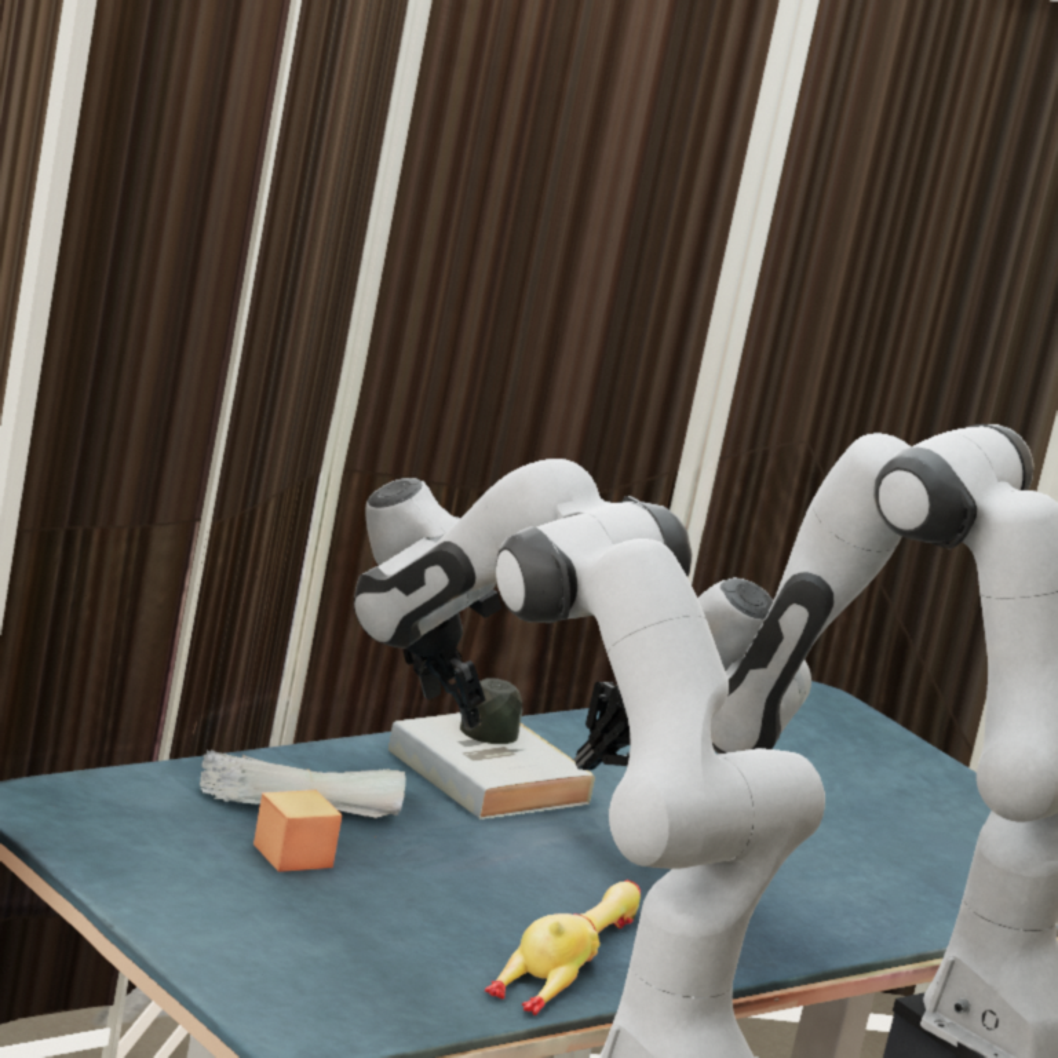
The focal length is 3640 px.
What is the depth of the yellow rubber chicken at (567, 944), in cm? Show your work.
Actual span ≈ 7.2 cm
Opposite edges: (541, 918), (585, 962)
Span in the image = √((585 - 541)² + (962 - 918)²) = 62 px
Depth = focal length × actual span / span in the image = 3640 × 7.2 / 62 = 422.7 cm
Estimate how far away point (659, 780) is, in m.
3.69
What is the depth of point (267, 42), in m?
4.46
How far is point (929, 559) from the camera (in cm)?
516.1
